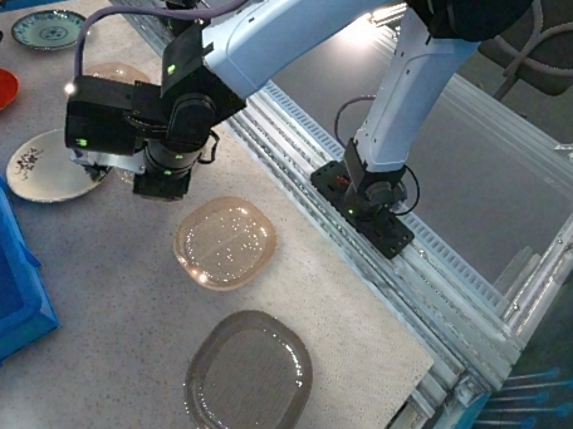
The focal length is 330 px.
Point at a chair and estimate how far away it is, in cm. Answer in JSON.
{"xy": [559, 19], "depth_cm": 132.6}
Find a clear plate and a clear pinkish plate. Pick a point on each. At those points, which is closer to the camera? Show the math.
Clear plate: at (244, 417), depth ≈ 38.1 cm
Clear pinkish plate: at (207, 250), depth ≈ 49.2 cm
Comparison: 38.1 < 49.2
Closer: clear plate
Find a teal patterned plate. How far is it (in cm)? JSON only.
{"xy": [62, 21], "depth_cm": 75.9}
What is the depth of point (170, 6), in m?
0.740
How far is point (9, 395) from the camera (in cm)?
36.4
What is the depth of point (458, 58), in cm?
30.3
